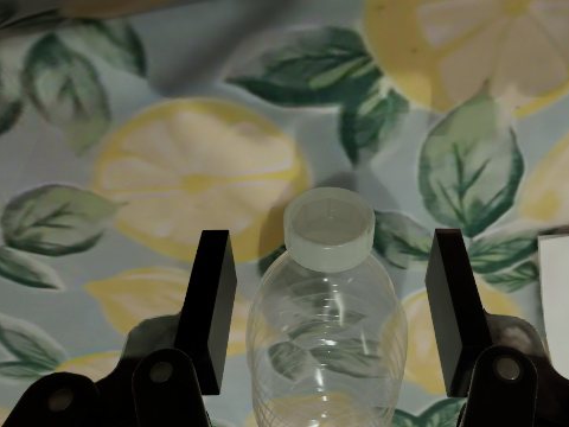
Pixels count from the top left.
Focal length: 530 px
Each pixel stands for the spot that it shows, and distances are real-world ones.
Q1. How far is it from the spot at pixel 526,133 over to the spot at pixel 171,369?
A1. 136 millimeters

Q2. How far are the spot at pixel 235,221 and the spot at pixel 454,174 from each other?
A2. 84 millimeters

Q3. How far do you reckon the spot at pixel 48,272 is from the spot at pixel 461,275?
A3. 179 millimeters

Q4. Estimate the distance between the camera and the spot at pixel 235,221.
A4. 207 millimeters

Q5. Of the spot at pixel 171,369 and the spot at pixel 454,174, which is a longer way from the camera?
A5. The spot at pixel 454,174

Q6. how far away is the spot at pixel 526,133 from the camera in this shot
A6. 173 millimeters

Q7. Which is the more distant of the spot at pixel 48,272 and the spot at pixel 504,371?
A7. The spot at pixel 48,272

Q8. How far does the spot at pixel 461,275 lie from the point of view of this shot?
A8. 125 millimeters

